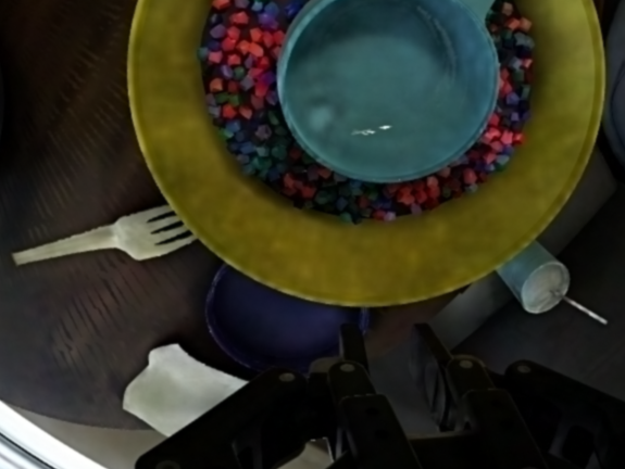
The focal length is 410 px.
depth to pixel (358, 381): 110 mm.
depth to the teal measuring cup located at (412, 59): 156 mm.
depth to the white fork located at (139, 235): 206 mm.
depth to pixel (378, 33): 149 mm.
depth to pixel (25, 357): 268 mm.
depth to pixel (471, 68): 149 mm.
